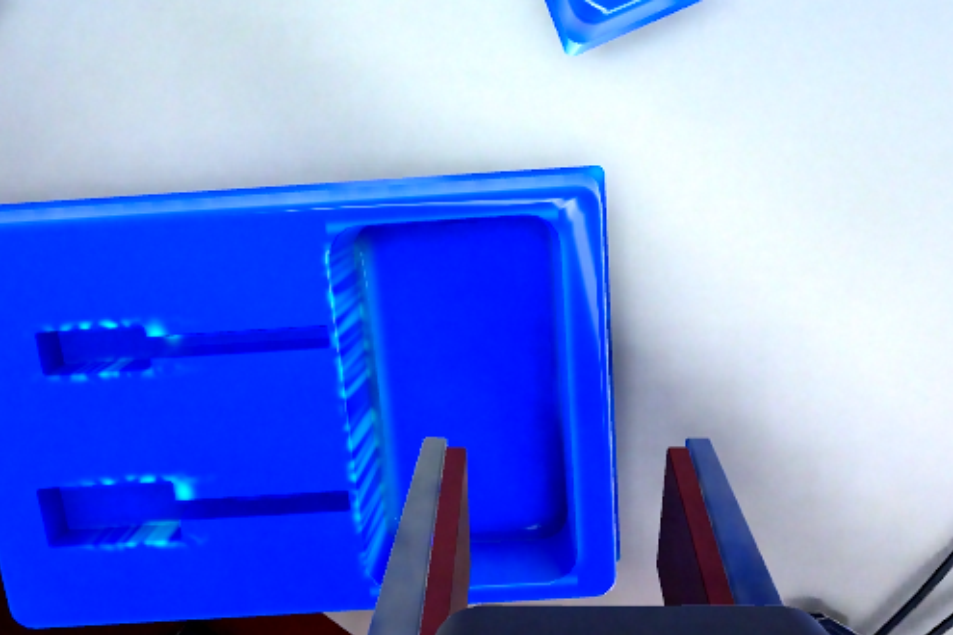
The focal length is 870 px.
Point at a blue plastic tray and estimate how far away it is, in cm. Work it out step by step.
Location: (314, 362)
Edges: (263, 186), (290, 613)
Span in pixels = sqrt((290 - 263)^2 + (613 - 186)^2) = 428 px
Physical span: about 9.8 cm
Distance = focal length * physical span / span in pixels = 870 * 9.8 / 428 = 19.9 cm
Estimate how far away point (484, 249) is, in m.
0.202
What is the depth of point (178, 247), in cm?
18.0
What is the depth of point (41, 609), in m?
0.202
